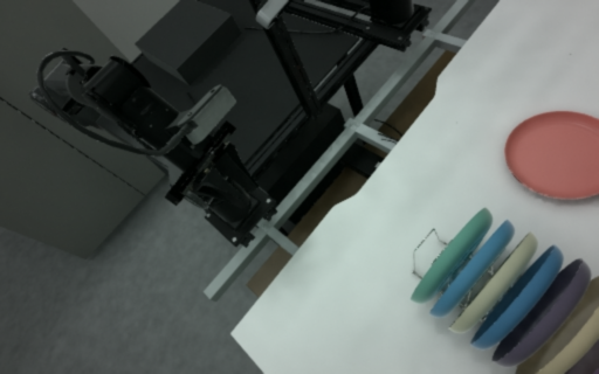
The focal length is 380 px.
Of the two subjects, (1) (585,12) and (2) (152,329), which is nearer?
(1) (585,12)

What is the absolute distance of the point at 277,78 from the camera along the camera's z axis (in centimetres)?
100.3

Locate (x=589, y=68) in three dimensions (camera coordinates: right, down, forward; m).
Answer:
(0.625, -0.257, 0.819)

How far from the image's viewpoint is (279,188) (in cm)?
125.8

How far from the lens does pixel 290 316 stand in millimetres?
779

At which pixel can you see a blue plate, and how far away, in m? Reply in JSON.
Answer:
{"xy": [453, 299], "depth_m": 0.546}

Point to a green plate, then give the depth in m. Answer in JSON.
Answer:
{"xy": [428, 285], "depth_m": 0.568}

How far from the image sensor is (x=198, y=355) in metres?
1.60

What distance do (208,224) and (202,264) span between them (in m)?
0.20

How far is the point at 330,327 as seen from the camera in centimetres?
74.2

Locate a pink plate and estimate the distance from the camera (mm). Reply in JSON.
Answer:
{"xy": [564, 173], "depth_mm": 728}

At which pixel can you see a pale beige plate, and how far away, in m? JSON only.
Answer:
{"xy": [481, 305], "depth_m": 0.518}

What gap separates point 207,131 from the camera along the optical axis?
0.44m

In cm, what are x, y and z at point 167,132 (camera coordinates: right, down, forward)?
(-16.2, -6.7, 46.8)

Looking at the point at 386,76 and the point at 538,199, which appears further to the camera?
the point at 386,76

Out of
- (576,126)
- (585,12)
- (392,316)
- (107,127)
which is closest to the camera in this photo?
(107,127)

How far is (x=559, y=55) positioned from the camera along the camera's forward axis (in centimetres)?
85.6

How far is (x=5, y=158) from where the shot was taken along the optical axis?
1.52m

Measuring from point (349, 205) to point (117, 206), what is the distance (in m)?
1.56

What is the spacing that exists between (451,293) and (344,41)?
27.54 inches

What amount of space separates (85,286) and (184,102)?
55.67 inches
